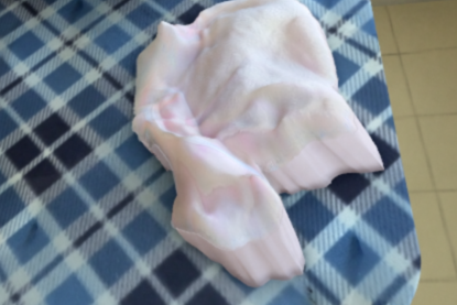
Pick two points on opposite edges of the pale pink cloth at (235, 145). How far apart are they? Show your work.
Actual size ≈ 23.6 cm
Opposite edges: (172, 174), (343, 97)
Size in the image = √((343 - 172)² + (174 - 97)²) = 188 px
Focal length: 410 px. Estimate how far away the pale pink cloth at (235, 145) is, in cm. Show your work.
Depth = focal length × actual size / size in the image = 410 × 23.6 / 188 = 51.5 cm
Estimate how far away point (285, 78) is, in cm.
55.4
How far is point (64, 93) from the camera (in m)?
0.656
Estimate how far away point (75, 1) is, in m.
0.738
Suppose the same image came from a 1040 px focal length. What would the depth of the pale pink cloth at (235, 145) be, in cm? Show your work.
Depth = focal length × actual size / size in the image = 1040 × 23.6 / 188 = 130.6 cm
